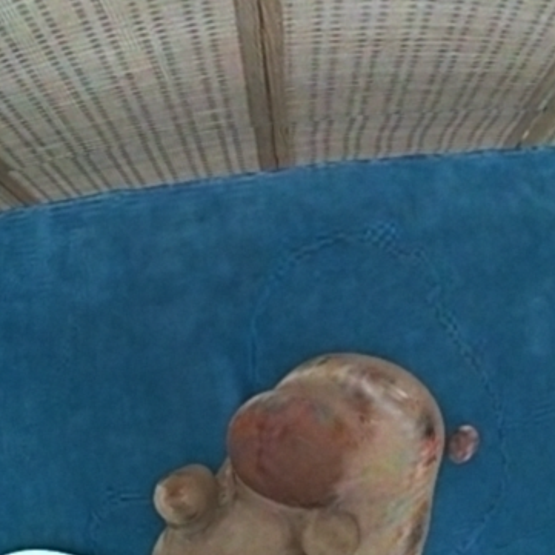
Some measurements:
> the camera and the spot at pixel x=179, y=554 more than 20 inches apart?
No.
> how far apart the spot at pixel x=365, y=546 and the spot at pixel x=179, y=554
~3.8 inches.
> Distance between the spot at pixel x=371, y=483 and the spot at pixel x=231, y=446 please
~2.6 inches.
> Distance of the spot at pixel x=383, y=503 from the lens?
~8.3 inches.
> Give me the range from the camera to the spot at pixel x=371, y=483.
~8.1 inches.
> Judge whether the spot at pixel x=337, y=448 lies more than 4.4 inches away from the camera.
Yes.
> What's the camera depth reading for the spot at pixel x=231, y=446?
~8.3 inches.
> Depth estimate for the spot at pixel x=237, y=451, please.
~8.1 inches.
